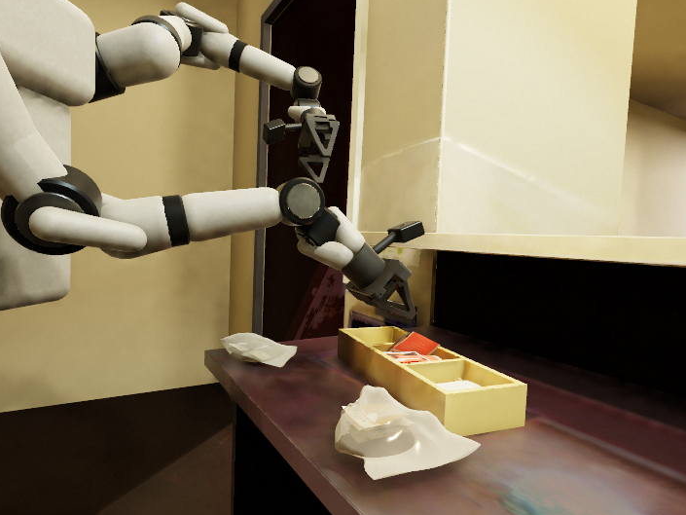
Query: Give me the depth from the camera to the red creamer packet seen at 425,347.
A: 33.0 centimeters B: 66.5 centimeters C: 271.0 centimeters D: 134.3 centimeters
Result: B
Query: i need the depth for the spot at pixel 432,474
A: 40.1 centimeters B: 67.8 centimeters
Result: A
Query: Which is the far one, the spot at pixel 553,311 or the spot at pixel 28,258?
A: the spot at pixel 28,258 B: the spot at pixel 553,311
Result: B
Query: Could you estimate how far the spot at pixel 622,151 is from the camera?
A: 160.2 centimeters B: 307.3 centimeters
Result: A
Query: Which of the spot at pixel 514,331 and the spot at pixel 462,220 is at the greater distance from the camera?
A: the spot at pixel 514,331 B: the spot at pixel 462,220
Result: B
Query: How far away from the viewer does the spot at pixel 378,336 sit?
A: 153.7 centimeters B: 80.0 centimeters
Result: B
